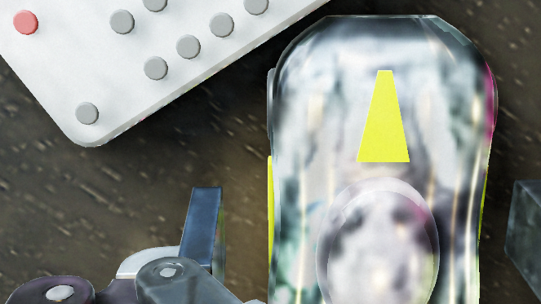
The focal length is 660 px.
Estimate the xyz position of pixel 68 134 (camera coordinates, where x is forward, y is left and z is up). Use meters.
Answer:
(0.163, 0.050, 0.004)

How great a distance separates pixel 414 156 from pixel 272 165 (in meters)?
0.033

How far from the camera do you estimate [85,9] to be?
0.497 ft

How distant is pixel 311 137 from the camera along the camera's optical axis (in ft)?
0.492

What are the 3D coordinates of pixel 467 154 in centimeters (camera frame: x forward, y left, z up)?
(15.0, -4.5, -0.1)

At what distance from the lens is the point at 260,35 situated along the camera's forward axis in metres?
0.152

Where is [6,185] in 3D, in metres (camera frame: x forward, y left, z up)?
(0.180, 0.072, -0.009)

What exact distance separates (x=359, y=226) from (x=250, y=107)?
0.143ft

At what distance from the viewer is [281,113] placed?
0.491ft

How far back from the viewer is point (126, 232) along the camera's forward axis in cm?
18.4

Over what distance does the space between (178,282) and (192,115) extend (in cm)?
6.3

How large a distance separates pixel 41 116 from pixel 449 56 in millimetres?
104

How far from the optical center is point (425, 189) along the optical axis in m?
0.154

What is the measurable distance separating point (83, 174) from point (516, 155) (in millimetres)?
116

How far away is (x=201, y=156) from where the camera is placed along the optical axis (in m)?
0.175

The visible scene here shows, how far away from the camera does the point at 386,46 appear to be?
14.8cm

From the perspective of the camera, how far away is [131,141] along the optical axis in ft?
0.571

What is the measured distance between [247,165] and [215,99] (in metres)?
0.020
